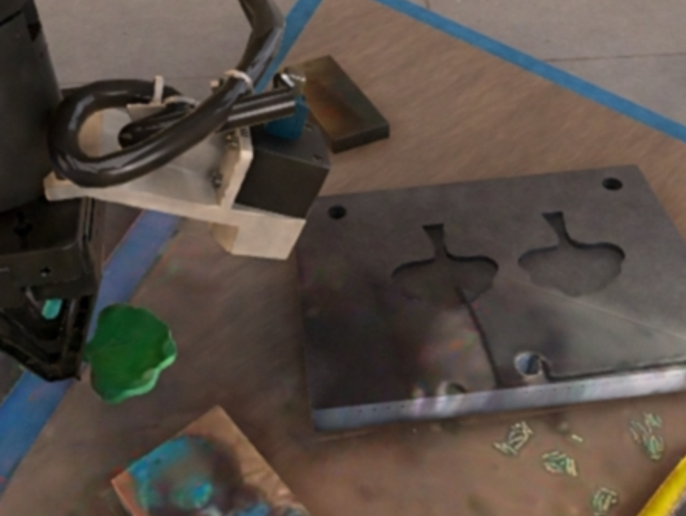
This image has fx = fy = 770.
Q: is the wooden block at (239, 507) closer than 20cm to the camera
True or false?
A: false
Q: is the grey metal mould plate at (505, 263) closer than 90cm to the camera
True or false?
A: true
Q: is the spot at (291, 288) closer than 80cm to the camera
True or false?
A: true
Q: is the spot at (44, 24) closer than 100cm to the camera
True or false?
A: true
Q: is the spot at (404, 350) closer than 50cm to the camera
True or false?
A: true
Q: is the spot at (379, 282) closer than 80cm to the camera
True or false?
A: true
